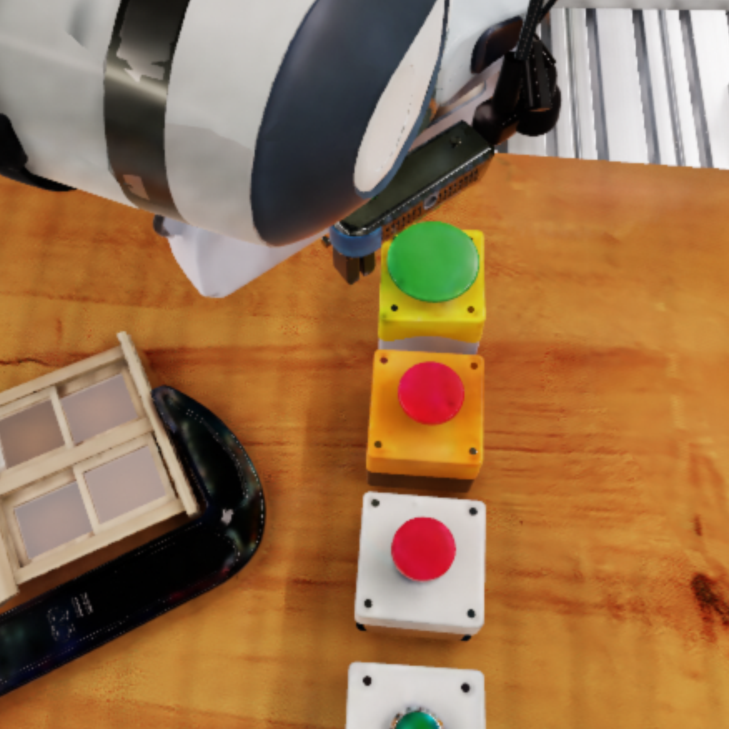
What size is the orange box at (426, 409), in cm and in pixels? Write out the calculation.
True span ≈ 9.3 cm
Edges: (422, 489), (430, 353)
Apparent span = √((430 − 422)² + (489 − 353)²) = 136 px
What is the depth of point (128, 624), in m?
0.534
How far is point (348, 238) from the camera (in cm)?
36.9
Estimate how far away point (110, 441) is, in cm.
58.3
